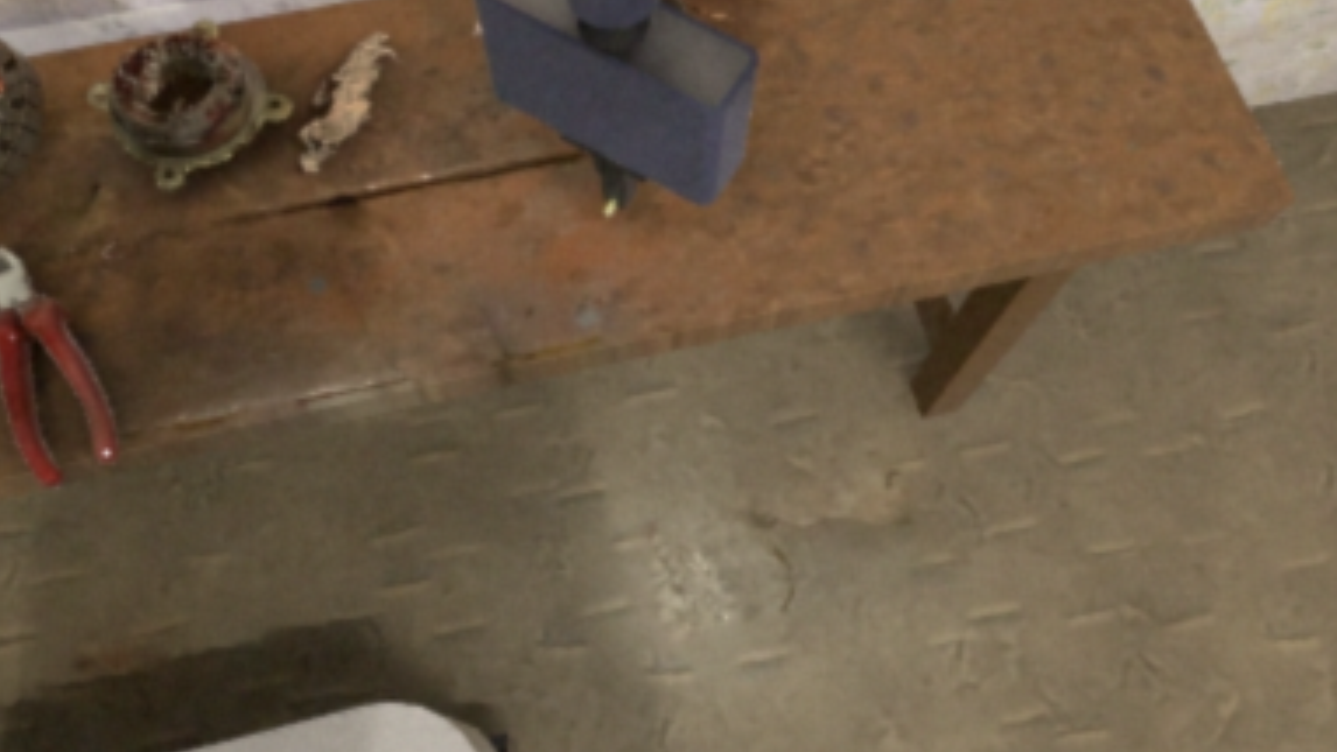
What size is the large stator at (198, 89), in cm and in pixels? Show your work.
Actual size ≈ 10.7 cm
Edges: (126, 148), (244, 53)
Size in pixels = √((244 − 126)² + (148 − 53)²) = 151 px
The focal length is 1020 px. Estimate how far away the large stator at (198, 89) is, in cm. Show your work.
Depth = focal length × actual size ÷ size in pixels = 1020 × 10.7 ÷ 151 = 72.3 cm
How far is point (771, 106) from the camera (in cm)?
75.2
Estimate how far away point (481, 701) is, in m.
1.068
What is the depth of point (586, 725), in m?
1.063
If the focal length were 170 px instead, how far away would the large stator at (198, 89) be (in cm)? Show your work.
Depth = focal length × actual size ÷ size in pixels = 170 × 10.7 ÷ 151 = 12.0 cm
